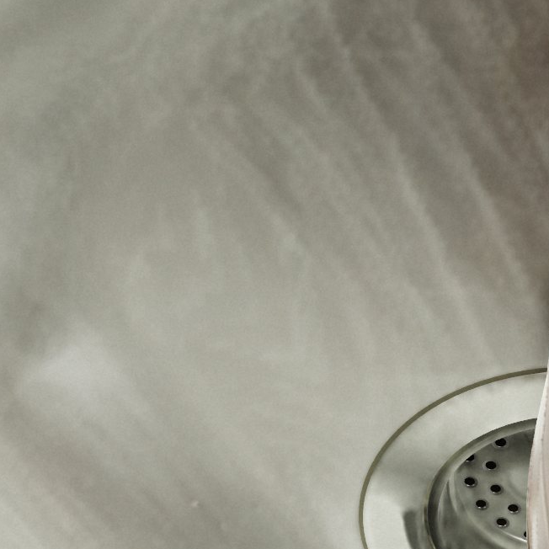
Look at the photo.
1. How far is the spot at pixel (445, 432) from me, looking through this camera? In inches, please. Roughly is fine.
9 inches.
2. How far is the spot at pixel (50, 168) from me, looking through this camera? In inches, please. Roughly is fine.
9 inches.
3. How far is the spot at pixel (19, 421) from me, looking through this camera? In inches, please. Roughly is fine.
9 inches.
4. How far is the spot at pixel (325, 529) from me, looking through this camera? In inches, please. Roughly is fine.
10 inches.
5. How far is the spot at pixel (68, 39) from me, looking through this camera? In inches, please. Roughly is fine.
8 inches.
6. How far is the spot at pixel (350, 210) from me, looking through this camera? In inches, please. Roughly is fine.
8 inches.
